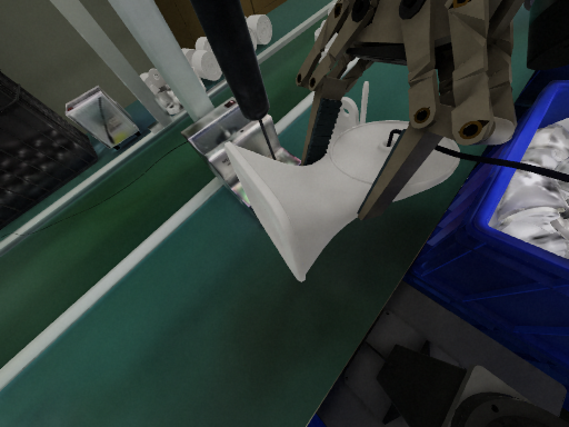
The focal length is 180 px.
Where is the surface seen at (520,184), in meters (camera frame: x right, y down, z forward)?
(0.518, -0.065, 0.401)

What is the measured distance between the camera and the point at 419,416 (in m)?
0.285

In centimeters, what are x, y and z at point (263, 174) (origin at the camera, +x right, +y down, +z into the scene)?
(-1.1, -2.0, 9.4)

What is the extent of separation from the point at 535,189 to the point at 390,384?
0.533m

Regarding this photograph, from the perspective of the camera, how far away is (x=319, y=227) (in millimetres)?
97

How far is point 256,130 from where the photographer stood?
11.49 inches

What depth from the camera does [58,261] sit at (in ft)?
1.598

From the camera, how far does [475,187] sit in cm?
56.4

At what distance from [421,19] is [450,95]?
0.119 feet

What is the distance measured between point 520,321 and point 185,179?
979 mm

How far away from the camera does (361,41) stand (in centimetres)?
9.8

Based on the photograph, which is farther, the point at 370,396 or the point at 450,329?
the point at 450,329

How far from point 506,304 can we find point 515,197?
27.4 cm

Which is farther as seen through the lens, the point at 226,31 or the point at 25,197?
the point at 25,197

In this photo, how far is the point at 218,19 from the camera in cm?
13.5

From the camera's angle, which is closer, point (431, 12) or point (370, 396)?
point (431, 12)

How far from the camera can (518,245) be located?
12.02 inches
